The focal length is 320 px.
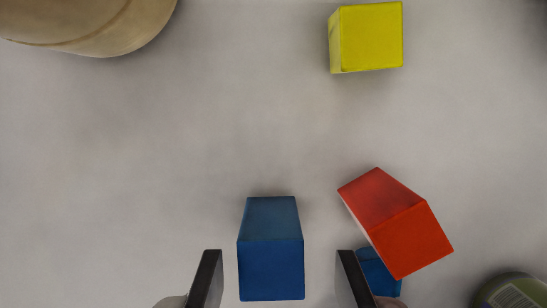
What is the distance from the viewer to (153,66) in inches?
7.03

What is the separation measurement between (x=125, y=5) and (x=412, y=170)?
0.572 feet

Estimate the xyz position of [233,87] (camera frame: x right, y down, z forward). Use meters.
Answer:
(-0.023, -0.038, 0.182)

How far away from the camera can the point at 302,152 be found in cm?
19.1

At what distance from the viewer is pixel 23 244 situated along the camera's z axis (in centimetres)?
19.7

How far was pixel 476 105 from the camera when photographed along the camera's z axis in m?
0.19

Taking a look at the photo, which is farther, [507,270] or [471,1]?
[507,270]

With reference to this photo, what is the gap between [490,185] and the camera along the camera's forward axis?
0.20 metres

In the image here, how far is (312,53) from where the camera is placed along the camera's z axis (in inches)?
7.07

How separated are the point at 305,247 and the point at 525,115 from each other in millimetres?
156

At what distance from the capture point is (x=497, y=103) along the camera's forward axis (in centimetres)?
18.8

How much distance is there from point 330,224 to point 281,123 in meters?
0.07

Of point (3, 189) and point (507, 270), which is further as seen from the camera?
point (507, 270)

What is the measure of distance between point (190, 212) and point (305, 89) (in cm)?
10.2

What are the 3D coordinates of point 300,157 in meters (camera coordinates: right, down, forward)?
(0.016, 0.002, 0.191)

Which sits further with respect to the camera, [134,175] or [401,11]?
[134,175]

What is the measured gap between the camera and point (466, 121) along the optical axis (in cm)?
19.0
